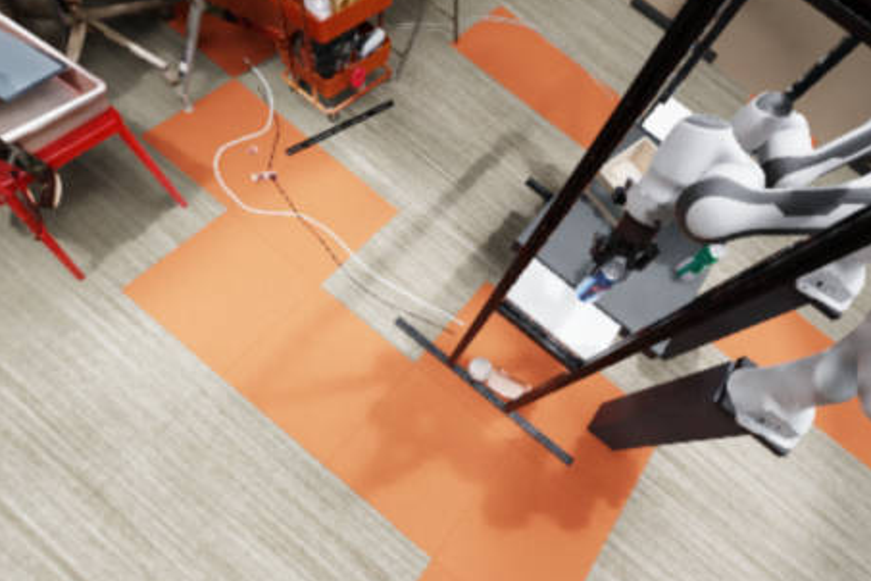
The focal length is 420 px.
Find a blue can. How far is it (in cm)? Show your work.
Position in the image: (614, 266)
Edge pixels: (577, 300), (622, 263)
Span in the image = √((622 − 577)² + (300 − 263)²) = 58 px
True span ≈ 13.4 cm
Depth = focal length × true span ÷ span in the image = 420 × 13.4 ÷ 58 = 97.0 cm
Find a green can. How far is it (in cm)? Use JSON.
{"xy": [708, 258], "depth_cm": 109.7}
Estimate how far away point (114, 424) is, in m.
1.428
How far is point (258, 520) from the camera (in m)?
1.421
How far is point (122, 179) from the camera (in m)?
1.705
